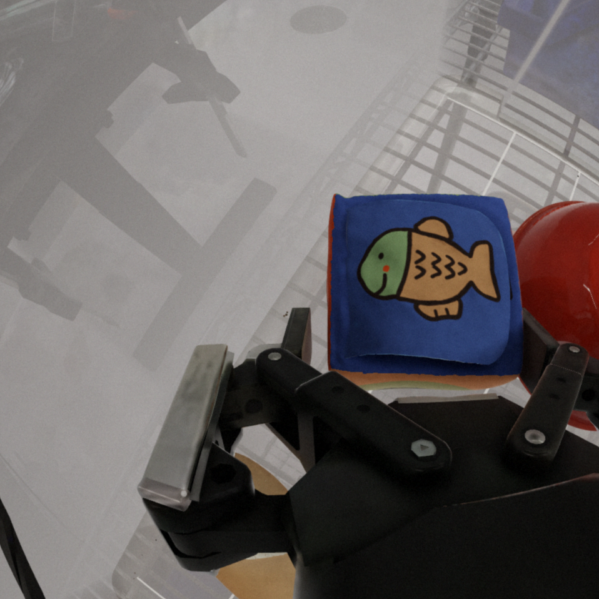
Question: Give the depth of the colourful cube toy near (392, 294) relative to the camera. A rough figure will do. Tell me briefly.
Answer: The camera is 5 in from the colourful cube toy near (392, 294).

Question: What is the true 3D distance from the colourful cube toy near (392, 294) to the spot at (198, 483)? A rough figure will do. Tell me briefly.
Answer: Roughly 3 in.

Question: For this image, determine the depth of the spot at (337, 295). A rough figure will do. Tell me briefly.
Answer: Approximately 6 in.

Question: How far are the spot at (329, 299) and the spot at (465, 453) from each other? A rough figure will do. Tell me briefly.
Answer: They're about 3 in apart.

